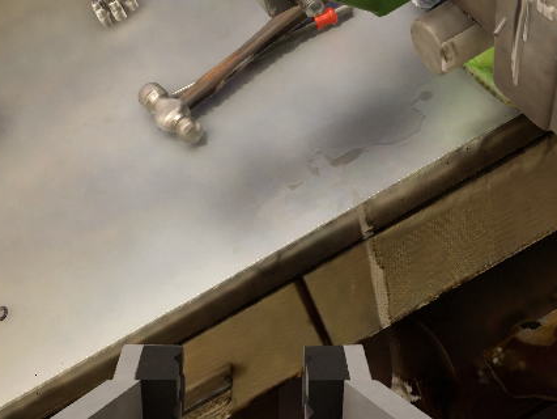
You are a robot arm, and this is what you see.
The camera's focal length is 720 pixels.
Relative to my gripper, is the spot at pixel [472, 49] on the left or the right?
Right.
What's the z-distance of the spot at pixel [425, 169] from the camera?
23.7 inches.
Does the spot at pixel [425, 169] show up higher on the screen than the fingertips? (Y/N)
Y.
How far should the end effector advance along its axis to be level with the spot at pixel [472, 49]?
8.5 inches.
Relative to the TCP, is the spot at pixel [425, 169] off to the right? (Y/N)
Y.
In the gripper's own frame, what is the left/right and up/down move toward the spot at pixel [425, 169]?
Right by 5.8 inches / down by 3.5 inches.
